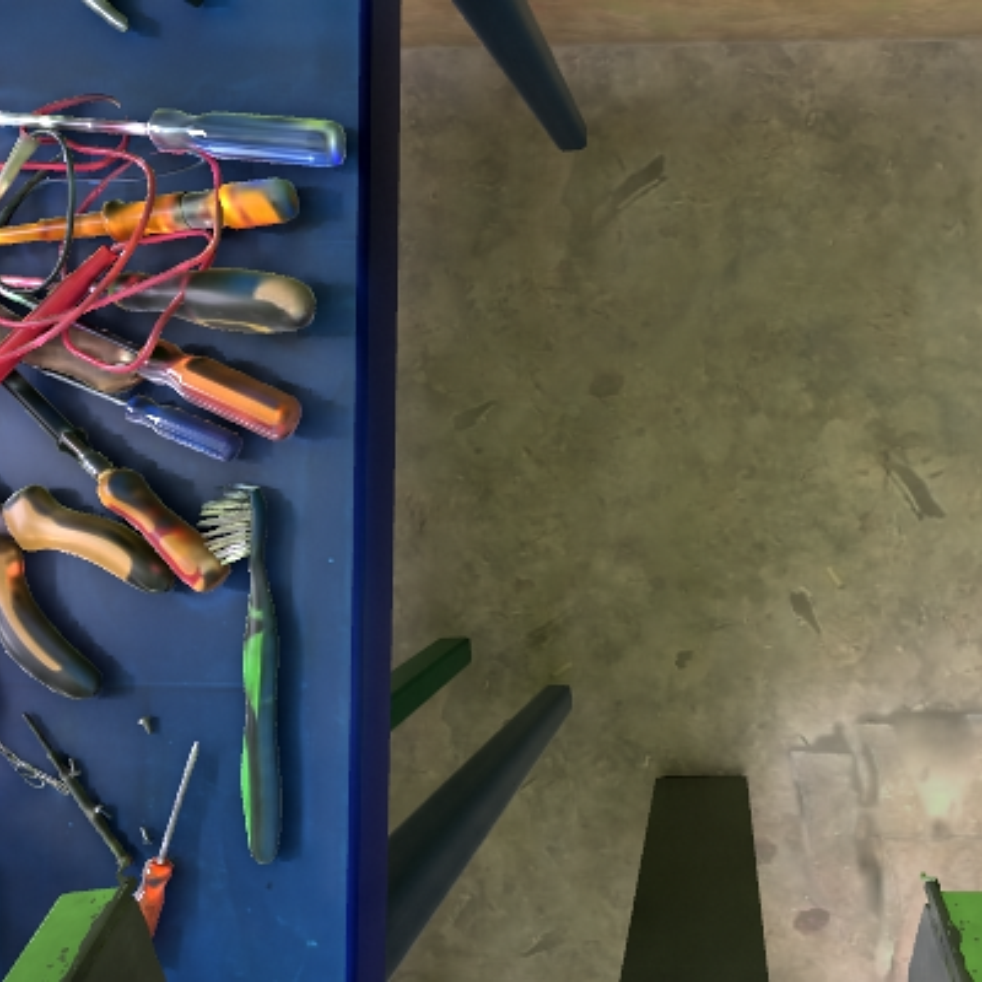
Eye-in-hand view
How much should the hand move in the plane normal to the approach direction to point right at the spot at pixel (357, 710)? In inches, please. Left 5.1 inches and down 8.6 inches
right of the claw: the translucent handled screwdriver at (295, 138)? Nope
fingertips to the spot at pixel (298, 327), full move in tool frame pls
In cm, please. Left 14.9 centimetres, down 3.2 centimetres and forward 35.5 centimetres
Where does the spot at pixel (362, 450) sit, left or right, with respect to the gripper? Left
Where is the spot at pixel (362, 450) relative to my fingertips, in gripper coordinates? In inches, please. Left 4.9 inches, down 3.7 inches and forward 13.7 inches
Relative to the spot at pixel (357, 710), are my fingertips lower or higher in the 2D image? Lower
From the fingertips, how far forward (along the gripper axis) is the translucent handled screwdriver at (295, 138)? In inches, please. 15.3 inches
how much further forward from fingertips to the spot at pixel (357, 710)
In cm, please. 29.6 centimetres
